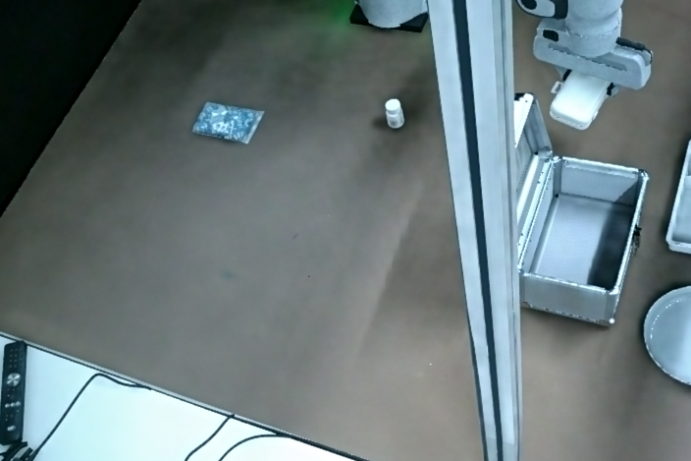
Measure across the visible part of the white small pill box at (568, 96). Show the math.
True size ~ 9.3 cm
Opposite edges: (550, 90), (599, 107)
Apparent size = sqrt((599 - 550)**2 + (107 - 90)**2) = 52 px
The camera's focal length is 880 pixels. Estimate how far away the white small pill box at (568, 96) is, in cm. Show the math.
Depth = focal length * true size / apparent size = 880 * 9.3 / 52 = 157.4 cm
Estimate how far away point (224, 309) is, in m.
1.701
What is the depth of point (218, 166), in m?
1.893
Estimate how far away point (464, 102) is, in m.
0.597
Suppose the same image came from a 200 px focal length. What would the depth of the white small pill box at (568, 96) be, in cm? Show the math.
Depth = focal length * true size / apparent size = 200 * 9.3 / 52 = 35.8 cm
